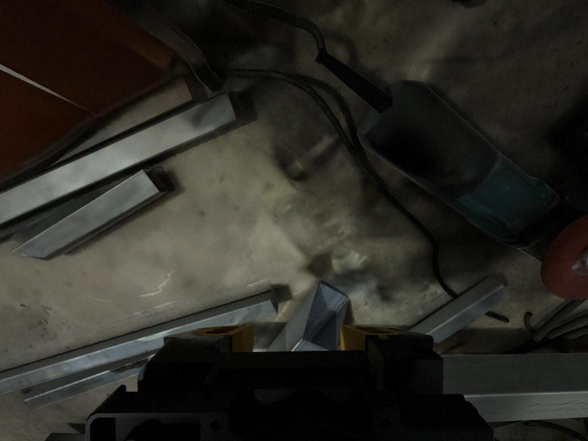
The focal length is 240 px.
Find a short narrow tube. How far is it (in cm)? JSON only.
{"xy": [48, 244], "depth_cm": 26.6}
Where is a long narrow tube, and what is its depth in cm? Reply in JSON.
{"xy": [39, 195], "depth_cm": 23.8}
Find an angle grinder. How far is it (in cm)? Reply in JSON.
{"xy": [504, 195], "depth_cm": 21.3}
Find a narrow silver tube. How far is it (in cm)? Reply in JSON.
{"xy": [266, 309], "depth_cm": 29.1}
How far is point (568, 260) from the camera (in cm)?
21.7
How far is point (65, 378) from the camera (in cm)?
34.5
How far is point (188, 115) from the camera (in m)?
0.217
